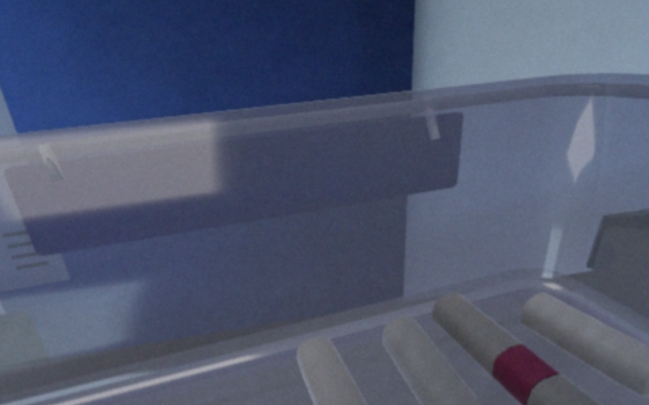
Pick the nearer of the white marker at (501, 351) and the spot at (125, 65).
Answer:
The white marker at (501, 351).
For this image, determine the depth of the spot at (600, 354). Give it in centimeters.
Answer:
11.3 centimetres.
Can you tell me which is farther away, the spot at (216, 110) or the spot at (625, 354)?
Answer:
The spot at (216, 110).
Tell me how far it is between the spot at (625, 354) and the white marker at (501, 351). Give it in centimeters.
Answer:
3.3 centimetres.
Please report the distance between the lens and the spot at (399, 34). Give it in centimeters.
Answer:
20.4 centimetres.
